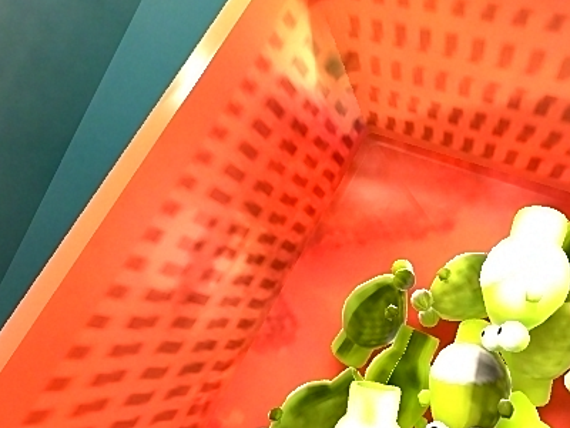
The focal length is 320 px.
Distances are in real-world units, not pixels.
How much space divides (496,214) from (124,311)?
176 millimetres

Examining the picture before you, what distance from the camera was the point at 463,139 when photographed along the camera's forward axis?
162mm

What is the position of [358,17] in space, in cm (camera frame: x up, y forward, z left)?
(8.6, 16.1, -3.8)

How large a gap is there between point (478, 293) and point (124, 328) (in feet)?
0.47

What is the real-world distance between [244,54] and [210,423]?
0.18 meters

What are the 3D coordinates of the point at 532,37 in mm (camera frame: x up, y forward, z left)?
(65, 110, -92)

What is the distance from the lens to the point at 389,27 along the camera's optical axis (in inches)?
6.00

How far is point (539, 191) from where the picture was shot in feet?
0.47

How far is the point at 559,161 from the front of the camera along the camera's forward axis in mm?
130

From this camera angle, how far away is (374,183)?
7.69 inches

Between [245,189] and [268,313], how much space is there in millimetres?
72

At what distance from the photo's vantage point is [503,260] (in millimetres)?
96

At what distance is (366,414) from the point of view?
0.337 ft

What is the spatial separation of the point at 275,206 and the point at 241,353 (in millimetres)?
83

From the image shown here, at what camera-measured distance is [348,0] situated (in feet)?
0.52

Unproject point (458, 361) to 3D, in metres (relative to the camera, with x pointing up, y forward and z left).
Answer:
(-0.056, 0.101, -0.065)

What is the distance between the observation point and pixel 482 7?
0.12 m

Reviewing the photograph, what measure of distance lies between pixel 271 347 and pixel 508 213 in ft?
0.50
